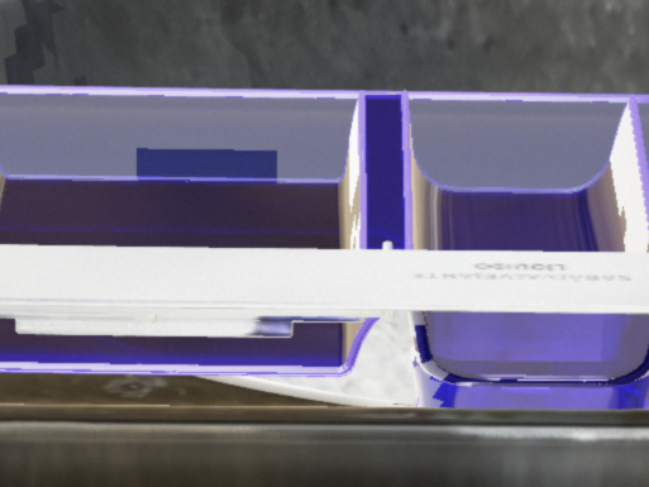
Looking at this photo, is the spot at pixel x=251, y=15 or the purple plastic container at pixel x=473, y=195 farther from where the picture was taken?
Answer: That's the spot at pixel x=251, y=15.
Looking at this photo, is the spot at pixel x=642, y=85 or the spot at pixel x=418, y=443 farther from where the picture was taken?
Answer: That's the spot at pixel x=642, y=85.
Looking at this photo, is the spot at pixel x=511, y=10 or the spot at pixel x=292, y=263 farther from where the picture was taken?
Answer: That's the spot at pixel x=511, y=10.
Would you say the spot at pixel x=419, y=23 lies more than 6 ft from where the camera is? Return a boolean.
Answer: False
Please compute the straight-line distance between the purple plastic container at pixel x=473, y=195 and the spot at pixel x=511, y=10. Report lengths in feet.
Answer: Best guess: 1.1 ft.
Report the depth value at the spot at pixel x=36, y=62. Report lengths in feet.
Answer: Depth: 4.2 ft.
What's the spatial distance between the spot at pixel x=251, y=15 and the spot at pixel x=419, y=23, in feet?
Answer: About 0.2 ft apart.
